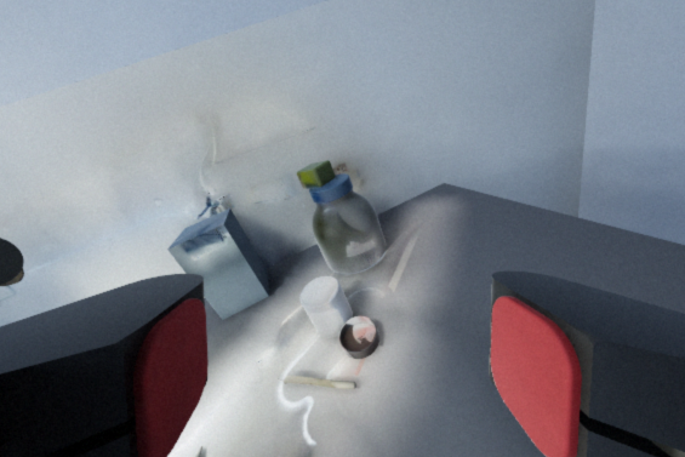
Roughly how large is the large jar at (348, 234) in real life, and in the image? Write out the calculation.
Real size ≈ 19.3 cm
Opposite edges: (326, 184), (365, 269)
Size in the image = √((365 - 326)² + (269 - 184)²) = 94 px
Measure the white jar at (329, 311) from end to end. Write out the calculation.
Real size ≈ 8.9 cm
Opposite edges: (314, 280), (339, 330)
Size in the image = √((339 - 314)² + (330 - 280)²) = 56 px
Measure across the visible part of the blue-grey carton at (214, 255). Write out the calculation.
Real size ≈ 21.9 cm
Opposite edges: (195, 223), (246, 307)
Size in the image = √((246 - 195)² + (307 - 223)²) = 98 px
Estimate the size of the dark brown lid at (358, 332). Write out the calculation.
Real size ≈ 6.2 cm
Opposite edges: (358, 316), (358, 358)
Size in the image = 358 - 316 = 42 px
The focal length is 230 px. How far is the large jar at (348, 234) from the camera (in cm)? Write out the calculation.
Distance = focal length · real size / size in the image = 230 · 19.3 / 94 = 47.2 cm
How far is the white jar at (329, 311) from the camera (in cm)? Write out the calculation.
Distance = focal length · real size / size in the image = 230 · 8.9 / 56 = 36.6 cm
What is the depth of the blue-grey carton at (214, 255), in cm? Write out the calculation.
Distance = focal length · real size / size in the image = 230 · 21.9 / 98 = 51.4 cm
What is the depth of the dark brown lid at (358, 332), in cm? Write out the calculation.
Distance = focal length · real size / size in the image = 230 · 6.2 / 42 = 34.0 cm
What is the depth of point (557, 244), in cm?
37.8
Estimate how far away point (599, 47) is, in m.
0.712
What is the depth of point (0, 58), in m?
0.392
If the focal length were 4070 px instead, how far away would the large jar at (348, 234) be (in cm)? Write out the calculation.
Distance = focal length · real size / size in the image = 4070 · 19.3 / 94 = 835.6 cm
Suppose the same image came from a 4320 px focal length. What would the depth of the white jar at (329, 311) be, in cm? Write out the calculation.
Distance = focal length · real size / size in the image = 4320 · 8.9 / 56 = 686.6 cm
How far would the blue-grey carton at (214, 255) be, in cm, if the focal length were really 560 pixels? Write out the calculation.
Distance = focal length · real size / size in the image = 560 · 21.9 / 98 = 125.1 cm
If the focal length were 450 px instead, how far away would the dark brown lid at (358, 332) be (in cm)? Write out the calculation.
Distance = focal length · real size / size in the image = 450 · 6.2 / 42 = 66.4 cm
